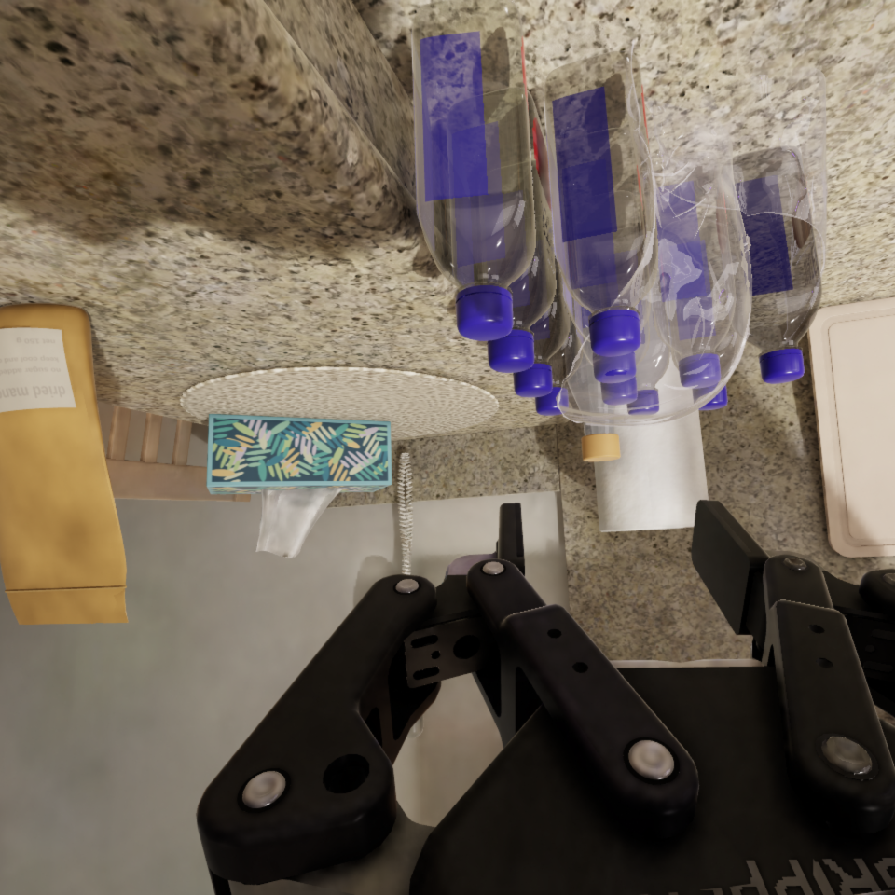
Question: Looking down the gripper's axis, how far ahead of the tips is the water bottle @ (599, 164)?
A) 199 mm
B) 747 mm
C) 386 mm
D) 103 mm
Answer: A

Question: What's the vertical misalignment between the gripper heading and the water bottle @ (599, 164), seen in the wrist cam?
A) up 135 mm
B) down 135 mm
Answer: A

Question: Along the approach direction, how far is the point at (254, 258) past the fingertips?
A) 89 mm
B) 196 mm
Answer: B

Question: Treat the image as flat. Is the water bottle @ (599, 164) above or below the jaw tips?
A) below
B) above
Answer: B

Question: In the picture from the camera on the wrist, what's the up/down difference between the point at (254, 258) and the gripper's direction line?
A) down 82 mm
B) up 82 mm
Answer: B

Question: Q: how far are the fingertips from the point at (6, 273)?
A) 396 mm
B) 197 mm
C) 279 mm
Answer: A

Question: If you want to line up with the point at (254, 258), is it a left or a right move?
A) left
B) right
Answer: A

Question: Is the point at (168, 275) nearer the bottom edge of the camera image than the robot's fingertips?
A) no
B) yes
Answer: A

